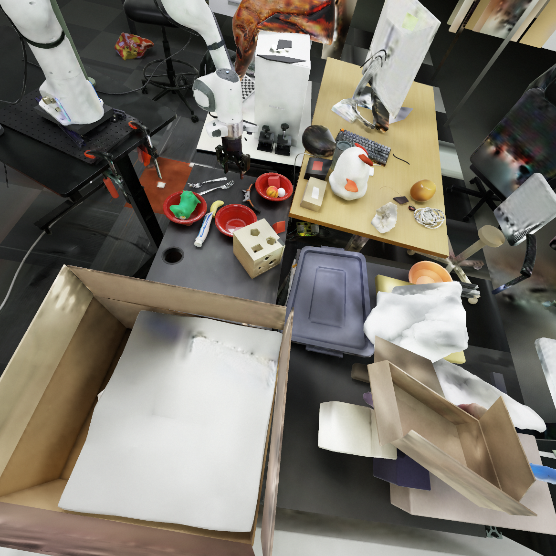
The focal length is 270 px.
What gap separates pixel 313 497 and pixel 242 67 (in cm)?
192.0

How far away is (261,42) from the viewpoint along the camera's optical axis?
1306 mm

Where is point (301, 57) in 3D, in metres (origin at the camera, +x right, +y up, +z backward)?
(0.114, 1.041, -1.291)

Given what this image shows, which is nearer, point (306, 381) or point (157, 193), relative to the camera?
point (306, 381)

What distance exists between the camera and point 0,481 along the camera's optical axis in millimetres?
516

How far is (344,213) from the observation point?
1274 mm

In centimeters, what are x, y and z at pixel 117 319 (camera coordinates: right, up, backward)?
(-49.8, -13.0, -83.4)

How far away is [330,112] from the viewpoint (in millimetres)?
1647

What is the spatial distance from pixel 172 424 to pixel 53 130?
1.157 meters

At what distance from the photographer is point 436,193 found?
144.0 cm

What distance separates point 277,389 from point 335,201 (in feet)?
3.165

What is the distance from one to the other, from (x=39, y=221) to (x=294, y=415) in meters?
2.007

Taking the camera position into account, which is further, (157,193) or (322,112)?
(157,193)

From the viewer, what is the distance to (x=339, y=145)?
1320 millimetres

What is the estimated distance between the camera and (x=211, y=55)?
916 mm

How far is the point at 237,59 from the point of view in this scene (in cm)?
146.1

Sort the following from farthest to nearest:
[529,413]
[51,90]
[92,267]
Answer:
1. [92,267]
2. [51,90]
3. [529,413]
